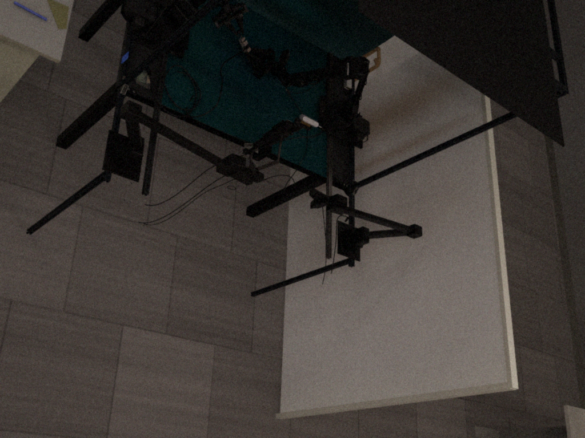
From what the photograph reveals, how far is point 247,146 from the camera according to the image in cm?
282.0

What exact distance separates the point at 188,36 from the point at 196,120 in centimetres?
35.8

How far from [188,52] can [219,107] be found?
25.7cm

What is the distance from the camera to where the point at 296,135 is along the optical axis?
3.053 m

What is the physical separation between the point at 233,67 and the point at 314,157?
54.6 cm

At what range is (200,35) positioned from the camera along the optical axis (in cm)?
284.6

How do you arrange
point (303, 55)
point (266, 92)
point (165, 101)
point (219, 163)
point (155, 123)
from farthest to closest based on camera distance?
1. point (303, 55)
2. point (266, 92)
3. point (165, 101)
4. point (219, 163)
5. point (155, 123)

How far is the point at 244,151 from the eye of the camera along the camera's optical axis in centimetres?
286.6

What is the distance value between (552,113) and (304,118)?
3.003 feet

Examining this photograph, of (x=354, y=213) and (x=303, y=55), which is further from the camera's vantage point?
(x=303, y=55)

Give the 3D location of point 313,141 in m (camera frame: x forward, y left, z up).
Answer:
(3.120, -0.099, 0.358)

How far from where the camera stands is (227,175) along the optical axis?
2502 mm

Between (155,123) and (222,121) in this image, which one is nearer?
(155,123)

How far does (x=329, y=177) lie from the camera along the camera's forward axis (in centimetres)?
309.1

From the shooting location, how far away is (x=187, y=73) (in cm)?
271.7

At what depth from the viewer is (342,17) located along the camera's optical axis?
3.190 meters

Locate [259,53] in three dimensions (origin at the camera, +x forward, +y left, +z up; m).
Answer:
(3.054, 0.149, 0.749)
